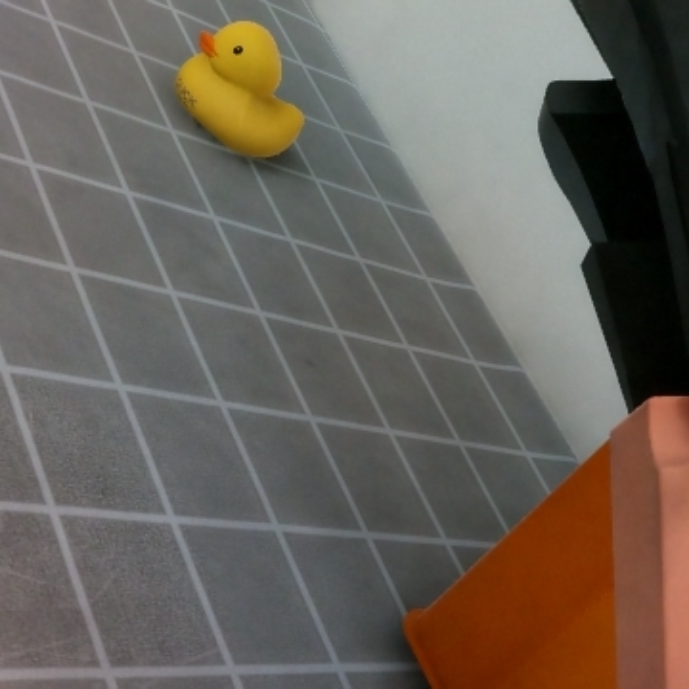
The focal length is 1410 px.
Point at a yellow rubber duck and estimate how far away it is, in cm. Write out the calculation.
Position in the image: (253, 121)
Edges: (213, 34), (259, 156)
Size in pixels = √((259 - 213)² + (156 - 34)²) = 130 px
Real size ≈ 5.1 cm
Depth = focal length × real size / size in pixels = 1410 × 5.1 / 130 = 55.3 cm
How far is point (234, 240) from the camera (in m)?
0.517
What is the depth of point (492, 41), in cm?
66.0
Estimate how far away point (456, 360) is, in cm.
57.2
